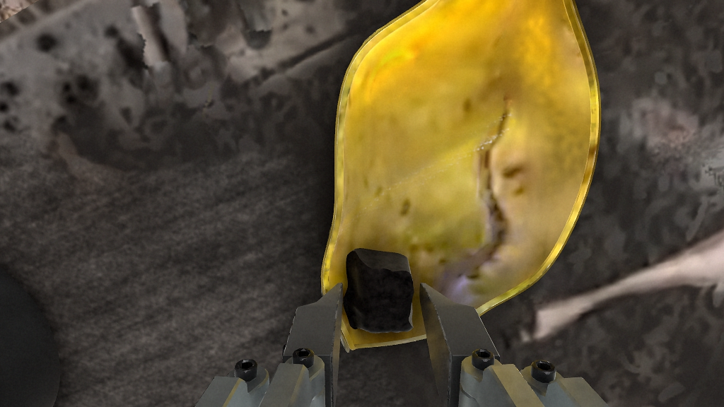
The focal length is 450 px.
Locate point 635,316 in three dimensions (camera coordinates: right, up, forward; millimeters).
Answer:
(117, -48, 193)

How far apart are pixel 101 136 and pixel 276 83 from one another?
71 millimetres

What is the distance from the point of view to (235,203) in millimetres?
180

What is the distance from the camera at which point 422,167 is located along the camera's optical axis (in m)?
0.175

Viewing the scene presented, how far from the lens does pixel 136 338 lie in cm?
19.6

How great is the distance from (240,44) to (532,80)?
105mm

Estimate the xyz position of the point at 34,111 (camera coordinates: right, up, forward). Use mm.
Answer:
(-125, 35, 172)

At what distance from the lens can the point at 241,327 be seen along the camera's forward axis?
0.639 feet

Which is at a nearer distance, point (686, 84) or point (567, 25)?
point (567, 25)

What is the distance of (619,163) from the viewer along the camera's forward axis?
6.94 inches

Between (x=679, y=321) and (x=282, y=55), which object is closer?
(x=282, y=55)

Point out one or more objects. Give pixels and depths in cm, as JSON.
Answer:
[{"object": "black chunk", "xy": [381, 285], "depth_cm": 16.5}]

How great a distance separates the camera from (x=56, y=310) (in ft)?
0.633

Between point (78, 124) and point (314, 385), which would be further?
point (78, 124)

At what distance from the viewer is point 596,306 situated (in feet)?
0.630

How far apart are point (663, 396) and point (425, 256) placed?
5.13 inches

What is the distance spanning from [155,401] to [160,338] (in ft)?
0.109

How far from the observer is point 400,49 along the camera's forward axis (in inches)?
6.03
